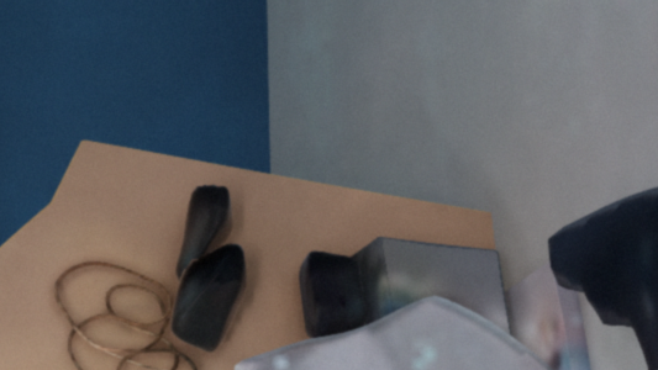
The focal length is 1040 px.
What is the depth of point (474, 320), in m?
1.05
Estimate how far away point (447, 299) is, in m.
1.09
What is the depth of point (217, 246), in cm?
103.0
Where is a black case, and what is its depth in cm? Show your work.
Position in the image: (200, 297)
Edge pixels: (186, 344), (231, 244)
Span in the image = √((231 − 186)² + (344 − 244)²) = 110 px
True span ≈ 10.4 cm
Depth = focal length × true span ÷ span in the image = 1040 × 10.4 ÷ 110 = 98.3 cm
